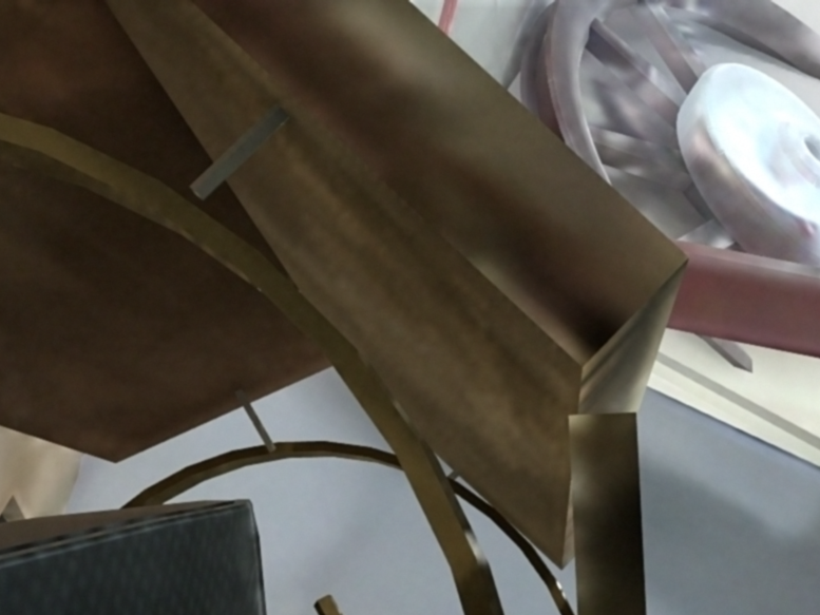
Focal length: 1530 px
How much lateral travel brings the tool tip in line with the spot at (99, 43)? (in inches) Probably 2.0 inches left.
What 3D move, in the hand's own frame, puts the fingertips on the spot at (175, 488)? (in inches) Move the gripper 3.5 inches left, 2.5 inches down and 6.5 inches forward.
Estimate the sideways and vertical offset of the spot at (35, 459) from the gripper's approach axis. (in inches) The sideways and vertical offset from the gripper's axis to the spot at (35, 459) is 6.9 inches left and 4.6 inches down.
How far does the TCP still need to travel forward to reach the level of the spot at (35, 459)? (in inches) 12.2 inches more.
